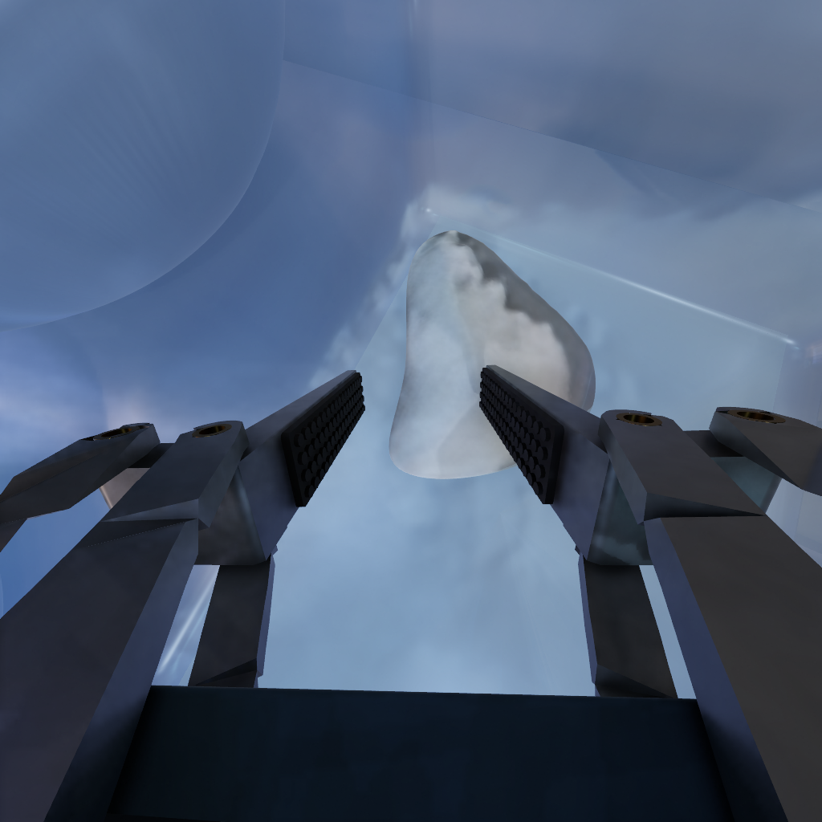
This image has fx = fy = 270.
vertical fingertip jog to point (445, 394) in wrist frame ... 6 mm down
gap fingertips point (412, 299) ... 65 mm
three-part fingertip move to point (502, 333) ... 44 mm right, then 25 mm up, then 27 mm forward
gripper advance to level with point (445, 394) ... 10 mm
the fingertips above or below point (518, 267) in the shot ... Below
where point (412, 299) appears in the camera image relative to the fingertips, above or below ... Above
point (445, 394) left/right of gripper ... Right
